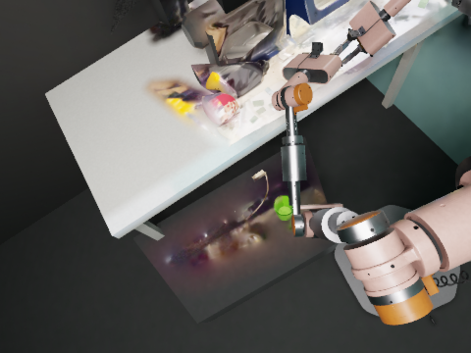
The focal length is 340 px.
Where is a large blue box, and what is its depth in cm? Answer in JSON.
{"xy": [311, 19], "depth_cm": 106.1}
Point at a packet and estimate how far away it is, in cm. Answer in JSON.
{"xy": [218, 112], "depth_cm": 114.1}
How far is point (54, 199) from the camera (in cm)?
196.6
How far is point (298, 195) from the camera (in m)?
0.870
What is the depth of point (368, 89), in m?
1.946
